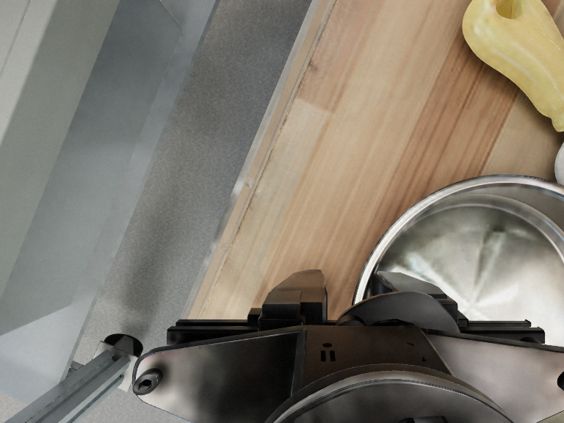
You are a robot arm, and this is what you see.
Query: In order to align with the point at 78,162, should the arm translate left or right? Return JSON.
Result: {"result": "left"}
Query: If the end effector should aim straight at the point at 95,224, what in-plane move is needed? (Unit: cm) Return JSON. Count left and up as positive.
Result: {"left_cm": 25.8, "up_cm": 0.0}
Query: Distance of the point at 126,80 from the gripper fingertips? (Unit: cm) Return JSON.
Result: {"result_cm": 35.7}
Query: how much up/down does the arm need to go, in the tool frame, to face the point at 78,162 straight on
(Unit: cm) Return JSON. Count up as positive.
Result: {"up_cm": 6.4}
Query: Find the depth of the point at 95,224. (Unit: cm) Return JSON.
Result: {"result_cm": 46.5}
Query: For this image, determine the depth of the point at 78,162. (Unit: cm) Return JSON.
Result: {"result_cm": 38.7}
